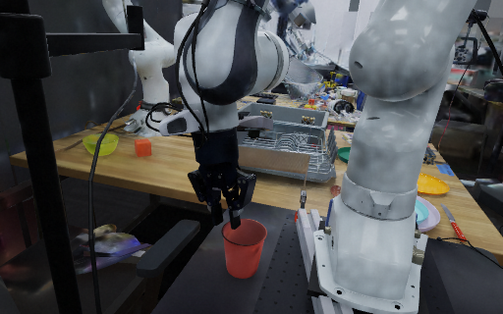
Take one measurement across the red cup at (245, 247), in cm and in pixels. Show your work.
Physical size ≈ 6.7 cm
Opposite edges: (225, 251), (263, 245)
Size in the image = √((263 − 225)² + (251 − 245)²) = 38 px
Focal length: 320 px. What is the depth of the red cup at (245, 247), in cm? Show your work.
Distance = focal length × physical size ÷ size in the image = 320 × 6.7 ÷ 38 = 56.4 cm
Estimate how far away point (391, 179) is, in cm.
47.8
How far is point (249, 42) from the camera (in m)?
0.36
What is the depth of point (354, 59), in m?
0.40
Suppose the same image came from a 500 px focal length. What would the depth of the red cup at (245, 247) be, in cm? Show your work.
Distance = focal length × physical size ÷ size in the image = 500 × 6.7 ÷ 38 = 88.2 cm
